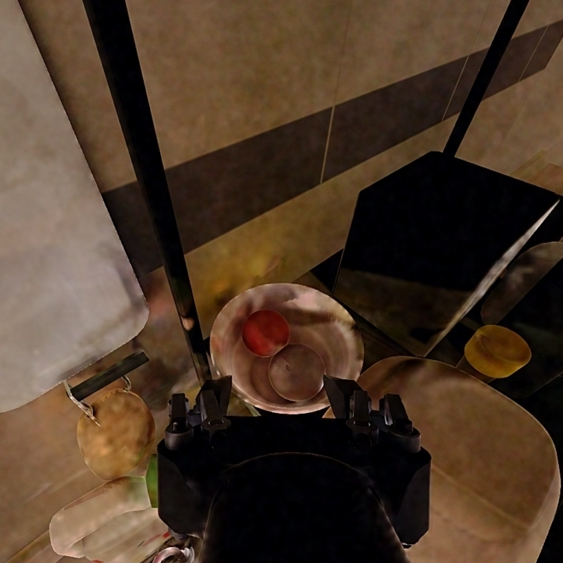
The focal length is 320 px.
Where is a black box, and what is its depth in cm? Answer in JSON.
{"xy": [407, 230], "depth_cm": 28.5}
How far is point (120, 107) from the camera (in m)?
0.172
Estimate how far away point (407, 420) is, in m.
0.109
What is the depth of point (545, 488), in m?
0.196
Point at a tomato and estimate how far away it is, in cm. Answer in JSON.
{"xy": [267, 334], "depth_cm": 30.4}
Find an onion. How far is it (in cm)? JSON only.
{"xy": [299, 380], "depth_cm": 29.0}
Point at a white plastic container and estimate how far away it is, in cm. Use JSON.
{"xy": [77, 529], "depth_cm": 32.9}
